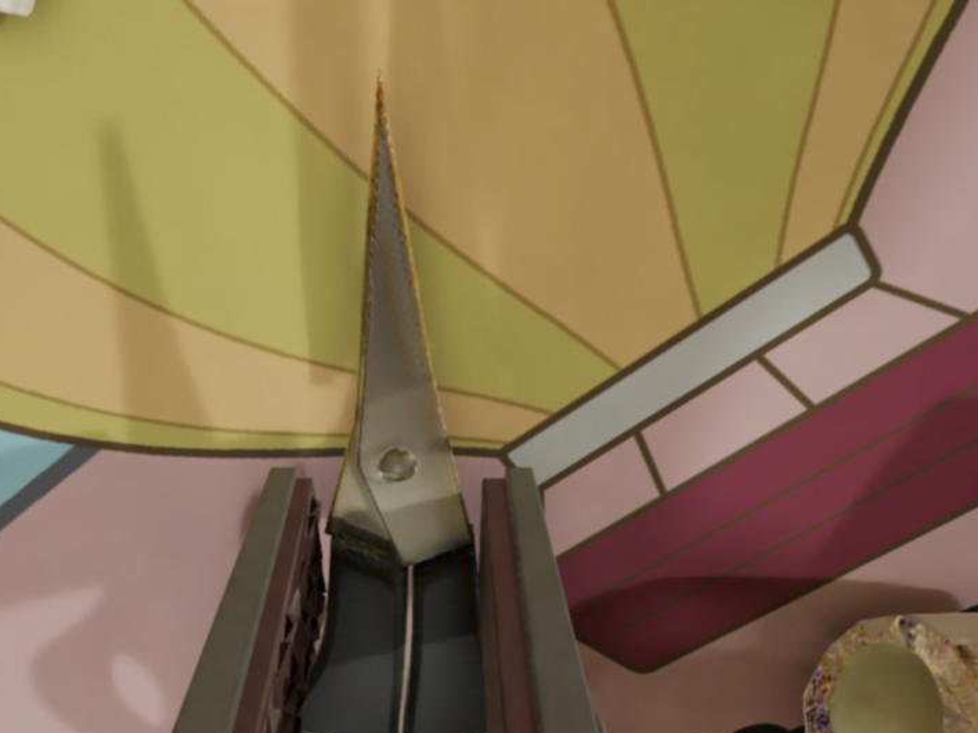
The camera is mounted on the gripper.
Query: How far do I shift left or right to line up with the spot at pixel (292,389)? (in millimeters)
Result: 18 mm to the left
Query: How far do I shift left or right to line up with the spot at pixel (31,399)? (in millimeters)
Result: 59 mm to the left
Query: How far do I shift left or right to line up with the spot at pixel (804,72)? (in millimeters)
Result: 51 mm to the right
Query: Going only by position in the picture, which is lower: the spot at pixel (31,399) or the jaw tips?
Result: the jaw tips
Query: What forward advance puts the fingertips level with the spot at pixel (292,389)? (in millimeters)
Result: 25 mm
